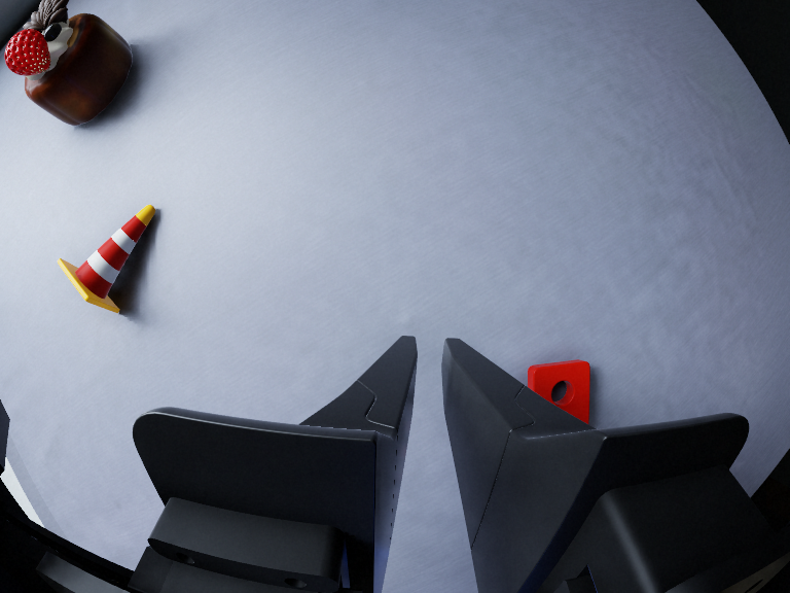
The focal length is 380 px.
- tool tip to pixel column 747, row 170 along axis (metres): 0.072
- gripper move to pixel column 671, row 160 (L/R, U/D, F/B) (metres): 0.126 to the right, 0.064 up and 0.068 forward
- lateral and vertical fingertip move to pixel column 747, row 170 (metres): 0.196 to the right and 0.070 up
